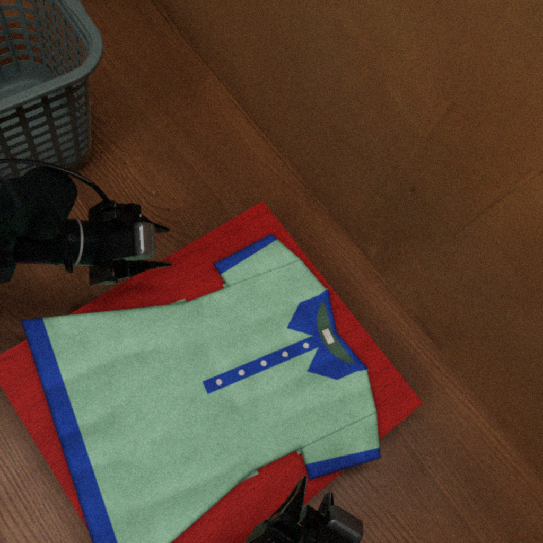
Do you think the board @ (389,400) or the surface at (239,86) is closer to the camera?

the board @ (389,400)

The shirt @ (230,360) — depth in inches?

around 32.6 inches

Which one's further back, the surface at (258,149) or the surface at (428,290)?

the surface at (258,149)

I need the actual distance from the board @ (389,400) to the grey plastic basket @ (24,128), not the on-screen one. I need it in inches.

around 26.4 inches

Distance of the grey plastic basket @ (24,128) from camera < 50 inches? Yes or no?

yes

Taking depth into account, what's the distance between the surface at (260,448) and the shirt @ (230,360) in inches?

around 5.2 inches

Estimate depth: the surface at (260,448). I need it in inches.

around 31.0 inches

